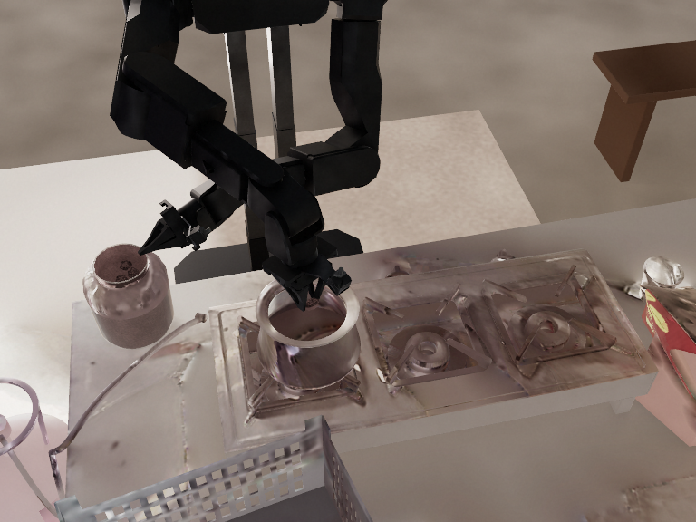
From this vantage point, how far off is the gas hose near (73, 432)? Approx. 1.44 m.
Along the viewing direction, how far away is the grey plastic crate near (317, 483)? Approx. 1.38 m.
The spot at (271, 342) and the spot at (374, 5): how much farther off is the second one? Approx. 0.26 m.
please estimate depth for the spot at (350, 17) Approx. 1.56 m.
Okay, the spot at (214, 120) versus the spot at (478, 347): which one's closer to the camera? The spot at (214, 120).
